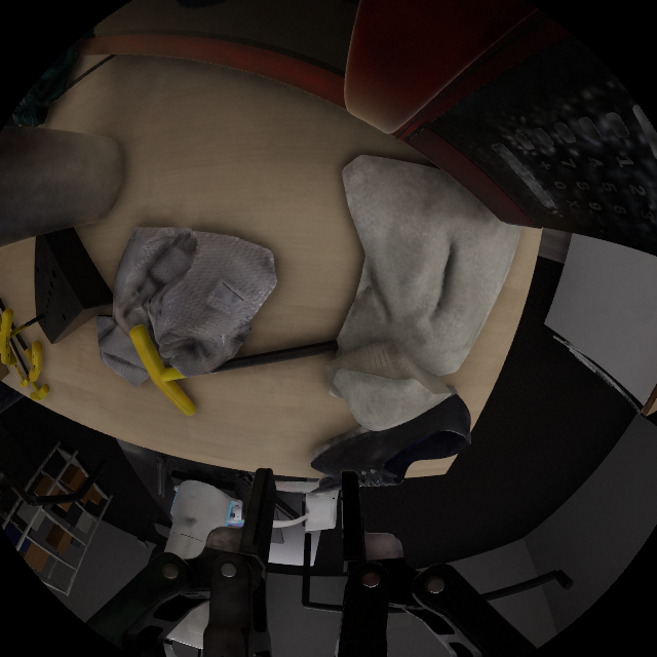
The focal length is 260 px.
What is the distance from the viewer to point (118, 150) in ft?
0.531

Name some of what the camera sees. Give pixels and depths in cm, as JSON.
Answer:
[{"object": "large yellow hex key", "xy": [165, 379], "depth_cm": 25.1}, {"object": "white cloth", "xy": [413, 342], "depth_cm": 22.1}, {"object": "grey cloth", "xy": [215, 288], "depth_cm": 19.8}, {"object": "black wedge hex key stand", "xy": [62, 269], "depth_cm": 17.2}]

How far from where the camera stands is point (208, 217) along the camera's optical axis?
20.7 centimetres

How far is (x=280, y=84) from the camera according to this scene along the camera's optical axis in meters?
0.156

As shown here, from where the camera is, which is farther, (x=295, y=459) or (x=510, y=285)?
(x=295, y=459)

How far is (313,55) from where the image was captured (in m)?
0.087

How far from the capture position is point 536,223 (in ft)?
0.440

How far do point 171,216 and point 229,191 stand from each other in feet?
0.208

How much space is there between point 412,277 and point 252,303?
0.132 meters

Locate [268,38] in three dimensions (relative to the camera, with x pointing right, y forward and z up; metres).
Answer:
(-0.033, 0.077, 0.158)

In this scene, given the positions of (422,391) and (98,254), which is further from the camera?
(98,254)

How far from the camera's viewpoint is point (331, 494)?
459 millimetres

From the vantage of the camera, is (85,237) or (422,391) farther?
(85,237)

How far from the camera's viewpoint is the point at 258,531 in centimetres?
6.5

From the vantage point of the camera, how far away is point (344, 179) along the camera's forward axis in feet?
0.621

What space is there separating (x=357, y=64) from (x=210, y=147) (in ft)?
0.641

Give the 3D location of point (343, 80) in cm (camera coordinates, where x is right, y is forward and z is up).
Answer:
(0.9, 10.6, 14.6)

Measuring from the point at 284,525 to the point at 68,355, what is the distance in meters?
0.535
